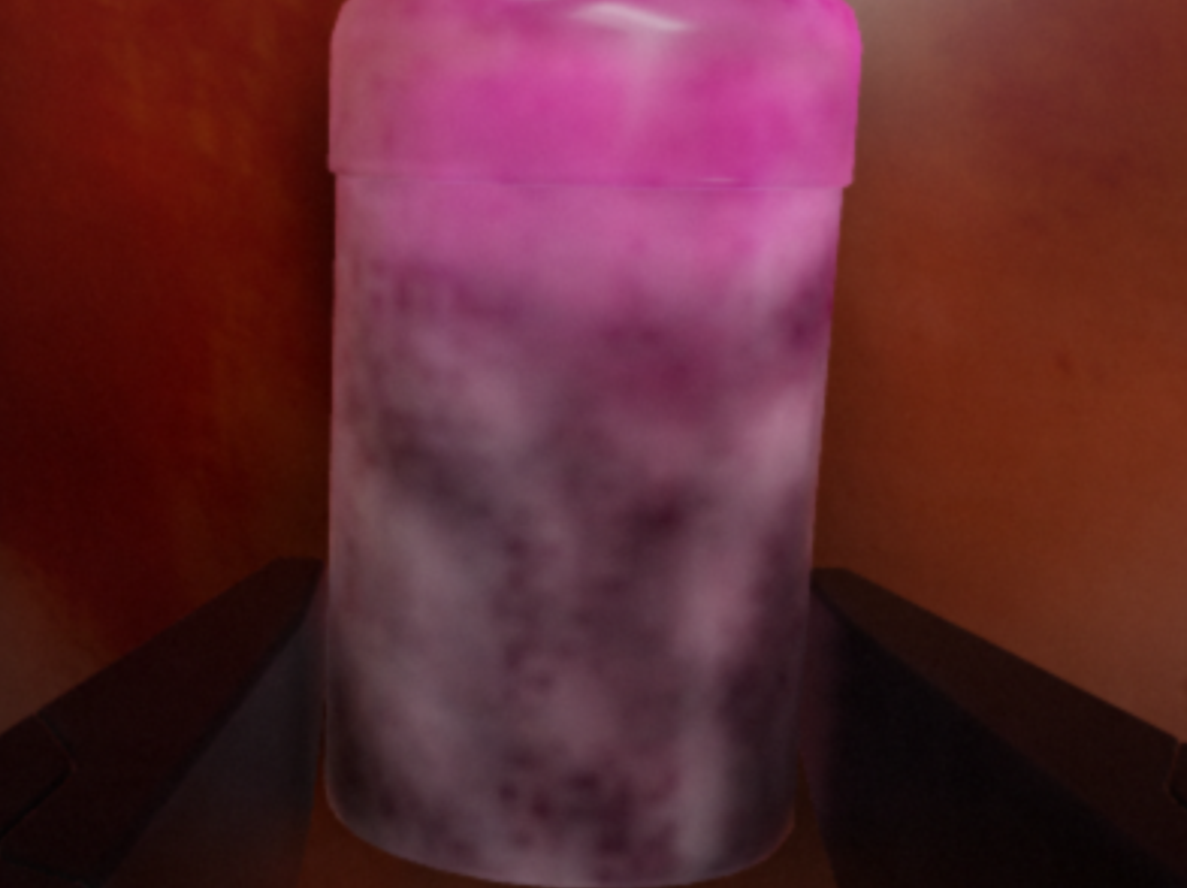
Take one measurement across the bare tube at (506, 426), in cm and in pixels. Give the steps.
Physical span ~ 3.4 cm
Edge pixels: (332, 425), (821, 428)
Span in pixels = sqrt((821 - 332)**2 + (428 - 425)**2) = 489 px
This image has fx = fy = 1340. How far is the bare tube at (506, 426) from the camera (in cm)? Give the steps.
Depth = focal length * physical span / span in pixels = 1340 * 3.4 / 489 = 9.3 cm
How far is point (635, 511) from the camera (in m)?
0.089
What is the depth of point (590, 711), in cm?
9.0
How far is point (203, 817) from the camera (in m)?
0.071
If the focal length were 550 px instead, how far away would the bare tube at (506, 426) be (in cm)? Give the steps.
Depth = focal length * physical span / span in pixels = 550 * 3.4 / 489 = 3.8 cm
